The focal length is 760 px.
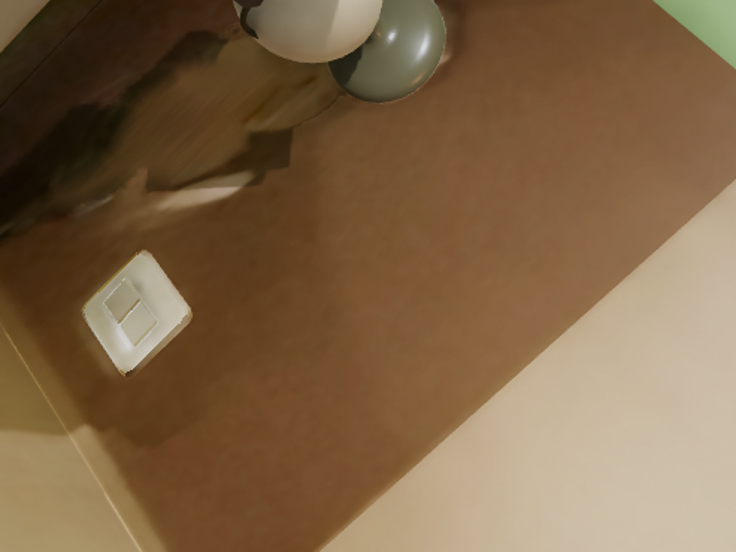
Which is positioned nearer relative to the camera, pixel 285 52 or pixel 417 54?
pixel 285 52

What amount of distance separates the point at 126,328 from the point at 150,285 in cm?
4.3

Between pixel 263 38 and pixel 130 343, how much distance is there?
0.300 meters

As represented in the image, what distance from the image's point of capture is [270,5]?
20.50 inches

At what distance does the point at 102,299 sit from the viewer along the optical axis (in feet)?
2.326

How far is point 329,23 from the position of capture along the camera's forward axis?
0.527 metres

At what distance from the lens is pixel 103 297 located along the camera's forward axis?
0.709 m

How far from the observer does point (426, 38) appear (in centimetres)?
62.3

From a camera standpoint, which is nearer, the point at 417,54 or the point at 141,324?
the point at 417,54

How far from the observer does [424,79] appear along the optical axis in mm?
631

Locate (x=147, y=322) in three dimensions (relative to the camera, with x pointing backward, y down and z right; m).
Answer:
(-0.680, 0.041, -0.192)

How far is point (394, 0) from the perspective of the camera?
0.634 m

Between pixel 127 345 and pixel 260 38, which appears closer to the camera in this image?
pixel 260 38

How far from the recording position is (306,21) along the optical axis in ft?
1.719

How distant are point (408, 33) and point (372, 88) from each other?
5.3 cm

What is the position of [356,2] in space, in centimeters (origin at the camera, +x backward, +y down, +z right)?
(-52.6, -18.9, -0.8)

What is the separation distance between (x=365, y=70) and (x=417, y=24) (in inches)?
2.25

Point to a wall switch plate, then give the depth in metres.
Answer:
(175,318), 0.678 metres
